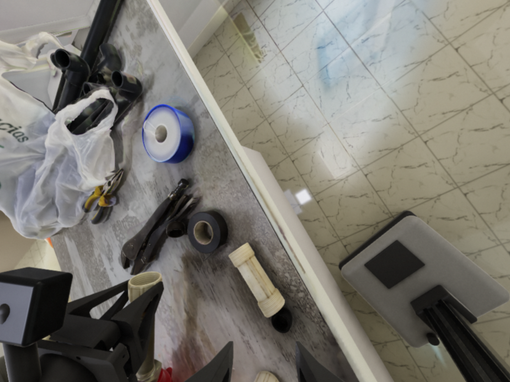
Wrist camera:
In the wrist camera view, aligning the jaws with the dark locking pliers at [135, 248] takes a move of 23.3 centimetres to the left and 1.3 centimetres up.
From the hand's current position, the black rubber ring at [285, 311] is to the right.
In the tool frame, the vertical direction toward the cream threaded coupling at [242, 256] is up.
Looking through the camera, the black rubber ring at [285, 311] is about 23.3 centimetres away.
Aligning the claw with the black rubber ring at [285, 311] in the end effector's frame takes 2.6 centimetres to the right and 3.7 centimetres down.
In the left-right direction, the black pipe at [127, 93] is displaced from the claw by 23.1 centimetres to the left.
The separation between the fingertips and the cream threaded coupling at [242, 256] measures 10.8 centimetres.
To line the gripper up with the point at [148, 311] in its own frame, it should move 14.3 centimetres to the left and 3.4 centimetres down.
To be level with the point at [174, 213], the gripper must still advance 16.4 centimetres.
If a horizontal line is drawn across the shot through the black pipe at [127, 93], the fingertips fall below it.
